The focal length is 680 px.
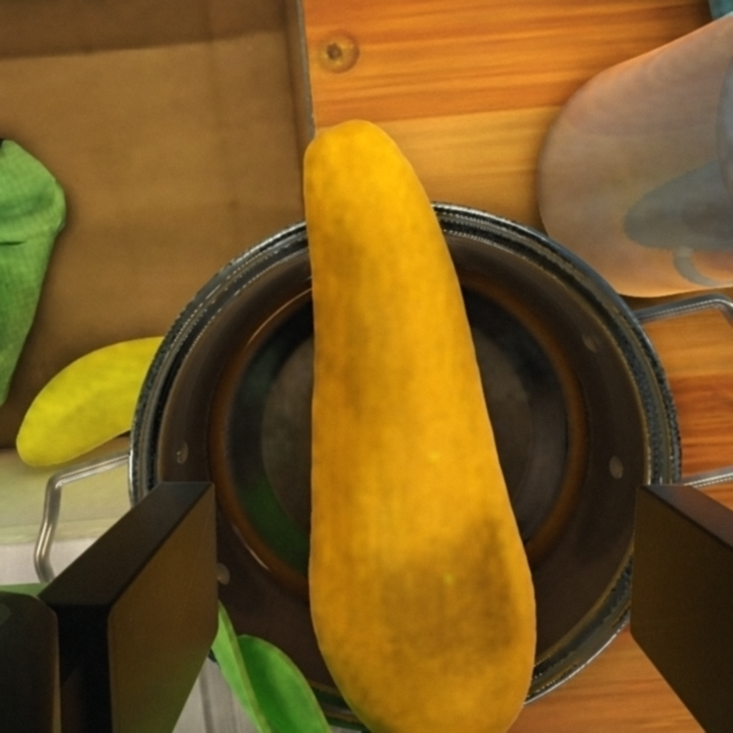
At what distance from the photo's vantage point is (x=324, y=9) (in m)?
0.14

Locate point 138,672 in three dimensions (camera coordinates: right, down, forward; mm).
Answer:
(-21, 28, 62)

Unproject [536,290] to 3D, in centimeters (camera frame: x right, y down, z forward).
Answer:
(3.4, -1.5, 13.8)

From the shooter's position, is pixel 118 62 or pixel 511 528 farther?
pixel 118 62

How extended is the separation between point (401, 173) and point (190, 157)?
0.14 metres

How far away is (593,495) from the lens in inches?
5.76

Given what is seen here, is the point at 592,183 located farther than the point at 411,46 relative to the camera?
No

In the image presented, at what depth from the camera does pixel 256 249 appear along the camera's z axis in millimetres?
115

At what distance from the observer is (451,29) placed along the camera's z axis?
139 mm

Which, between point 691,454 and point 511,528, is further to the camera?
point 691,454

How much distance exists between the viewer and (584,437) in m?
0.15

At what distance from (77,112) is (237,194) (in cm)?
5.6

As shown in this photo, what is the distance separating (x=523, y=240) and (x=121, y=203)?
6.18 inches

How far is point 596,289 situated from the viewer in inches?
4.62

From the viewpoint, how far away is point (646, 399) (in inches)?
4.84

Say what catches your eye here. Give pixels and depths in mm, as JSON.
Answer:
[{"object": "yellow squash", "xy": [383, 323], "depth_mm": 98}]

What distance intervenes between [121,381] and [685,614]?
183mm

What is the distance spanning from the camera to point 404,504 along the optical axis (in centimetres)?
10.0
